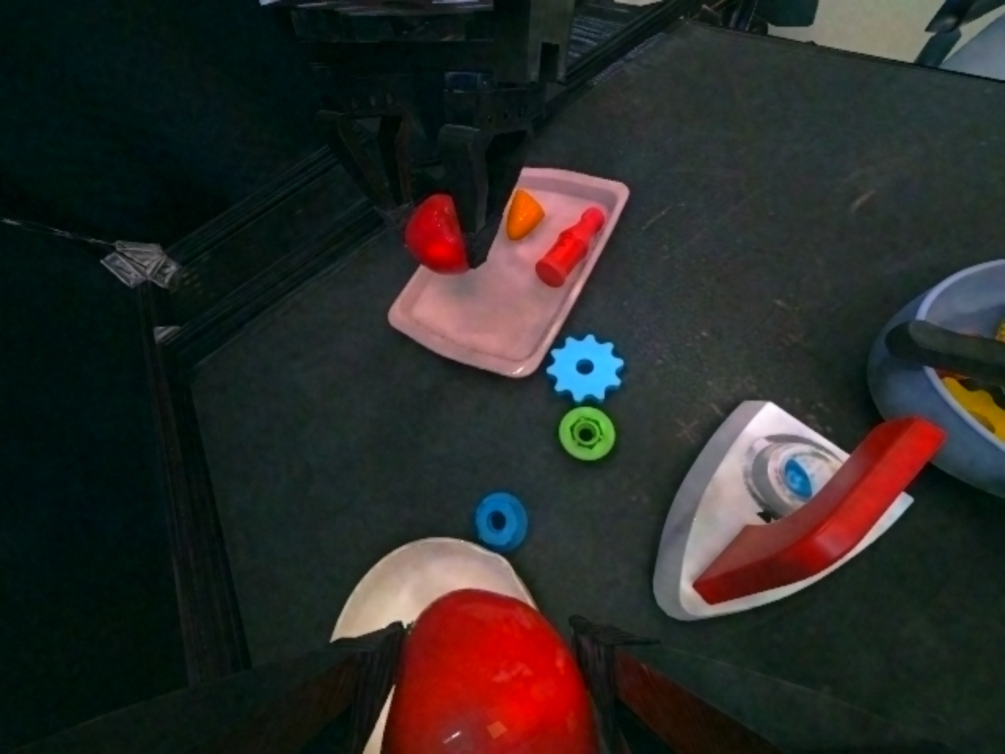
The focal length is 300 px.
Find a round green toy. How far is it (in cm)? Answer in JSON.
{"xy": [570, 424], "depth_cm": 19.7}
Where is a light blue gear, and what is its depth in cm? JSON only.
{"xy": [594, 387], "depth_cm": 20.8}
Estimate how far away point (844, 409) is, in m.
0.18
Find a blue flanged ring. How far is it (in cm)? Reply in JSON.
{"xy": [503, 541], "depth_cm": 17.8}
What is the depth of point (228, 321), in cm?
32.5
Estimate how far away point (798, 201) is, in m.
0.25
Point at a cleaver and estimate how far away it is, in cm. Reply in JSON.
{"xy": [971, 358], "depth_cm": 12.3}
